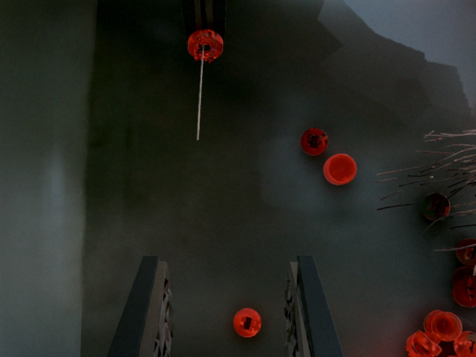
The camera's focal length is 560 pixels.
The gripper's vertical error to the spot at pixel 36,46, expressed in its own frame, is 2.6 centimetres up.
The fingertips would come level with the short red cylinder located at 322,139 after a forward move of 12.9 centimetres.
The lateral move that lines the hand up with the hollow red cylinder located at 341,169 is 5.2 centimetres to the right.
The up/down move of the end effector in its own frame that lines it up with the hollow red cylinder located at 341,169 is 2.4 centimetres down.
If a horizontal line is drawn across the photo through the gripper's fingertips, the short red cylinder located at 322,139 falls above it.
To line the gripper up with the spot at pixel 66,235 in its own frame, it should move 8.1 centimetres to the left and 5.4 centimetres down.
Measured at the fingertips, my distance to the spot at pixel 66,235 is 15.0 centimetres.
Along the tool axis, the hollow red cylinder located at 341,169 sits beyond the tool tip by 12.5 centimetres.
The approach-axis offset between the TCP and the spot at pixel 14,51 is 15.9 centimetres.
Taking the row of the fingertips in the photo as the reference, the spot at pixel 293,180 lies above it.
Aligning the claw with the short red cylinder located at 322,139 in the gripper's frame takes 4.3 centimetres to the right and 1.0 centimetres down.
